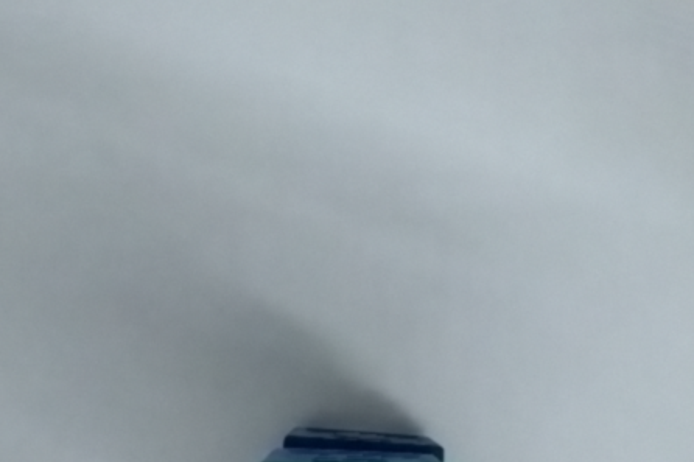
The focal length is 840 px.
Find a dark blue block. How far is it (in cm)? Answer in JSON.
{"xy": [355, 444], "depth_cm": 28.0}
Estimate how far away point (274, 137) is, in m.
0.366
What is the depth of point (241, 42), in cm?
37.8
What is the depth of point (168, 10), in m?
0.381
